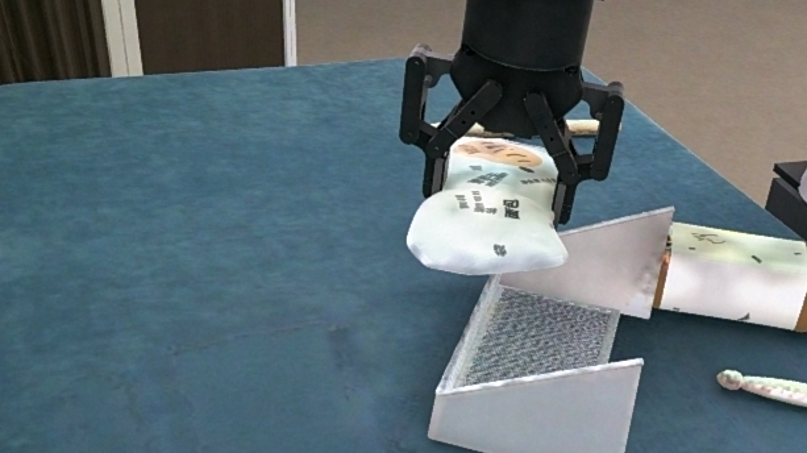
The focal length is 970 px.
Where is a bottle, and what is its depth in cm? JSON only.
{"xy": [806, 286], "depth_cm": 75.7}
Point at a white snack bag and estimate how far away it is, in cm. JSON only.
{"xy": [491, 213], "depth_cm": 61.7}
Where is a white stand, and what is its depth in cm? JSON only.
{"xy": [565, 407], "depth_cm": 59.5}
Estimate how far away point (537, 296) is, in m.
0.79
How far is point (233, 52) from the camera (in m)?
1.72
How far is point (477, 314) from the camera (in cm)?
69.1
